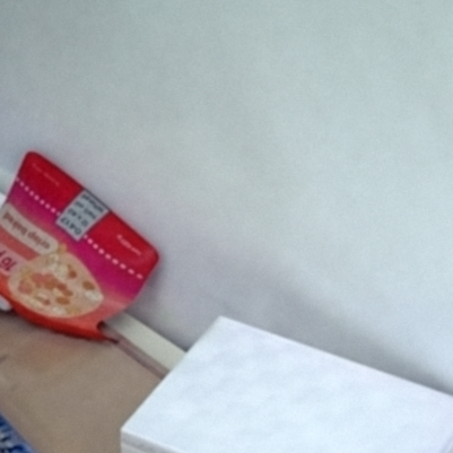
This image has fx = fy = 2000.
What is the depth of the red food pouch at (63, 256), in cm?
273.9
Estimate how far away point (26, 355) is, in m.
2.613
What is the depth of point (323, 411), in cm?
231.2
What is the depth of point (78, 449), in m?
2.486
